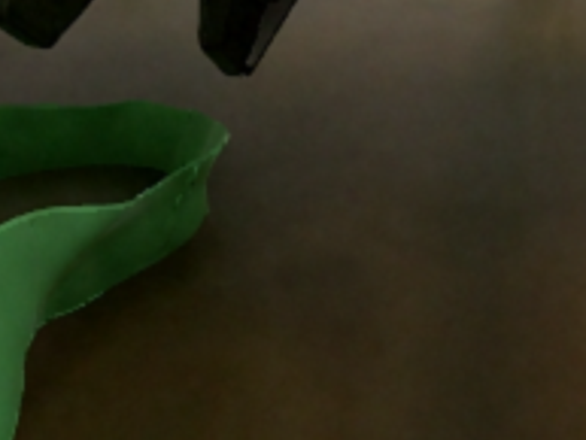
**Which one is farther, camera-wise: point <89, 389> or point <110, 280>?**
point <110, 280>

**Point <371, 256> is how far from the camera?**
17.0 centimetres

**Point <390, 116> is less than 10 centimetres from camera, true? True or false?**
false

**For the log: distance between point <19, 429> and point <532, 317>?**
7.4 centimetres

